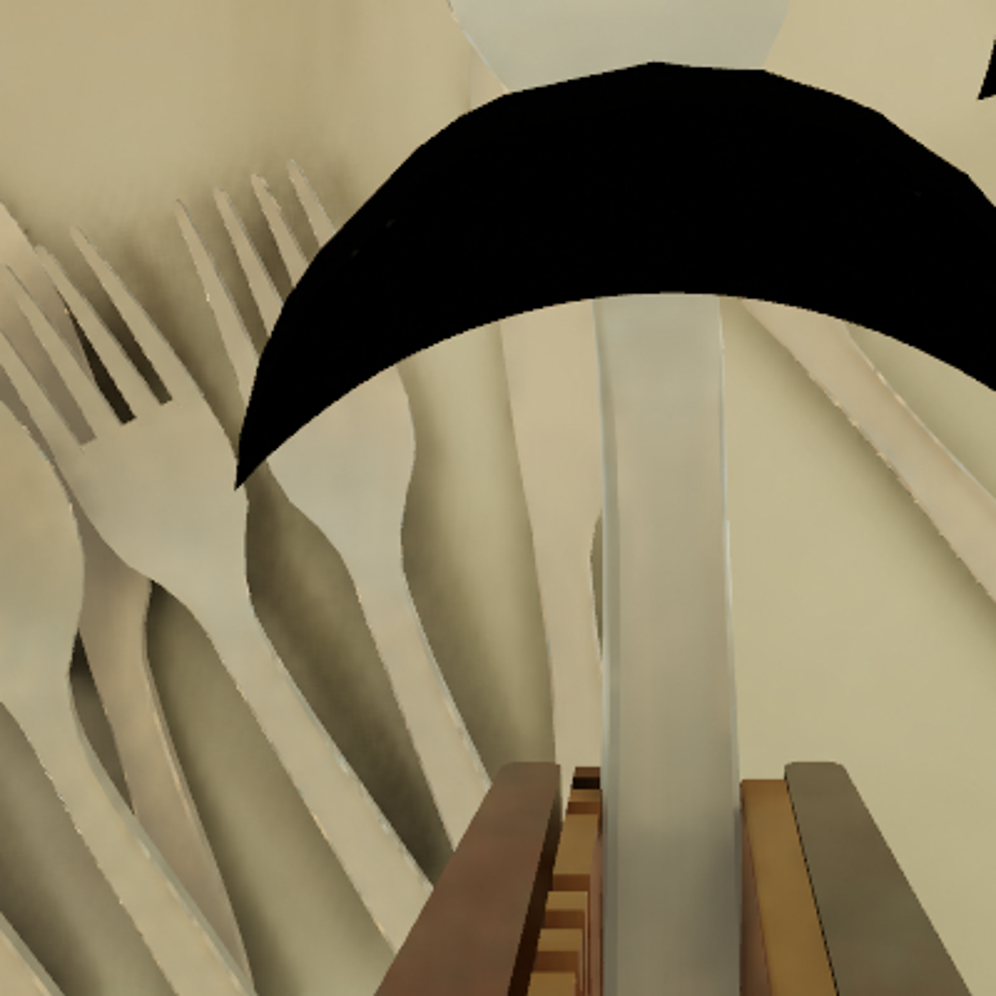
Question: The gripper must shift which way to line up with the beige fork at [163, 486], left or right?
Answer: It's left for the beige fork at [163, 486].

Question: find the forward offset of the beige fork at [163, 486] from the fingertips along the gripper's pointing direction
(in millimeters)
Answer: Approximately 114 mm.

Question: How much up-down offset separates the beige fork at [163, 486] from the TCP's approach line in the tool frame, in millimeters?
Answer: About 10 mm up.

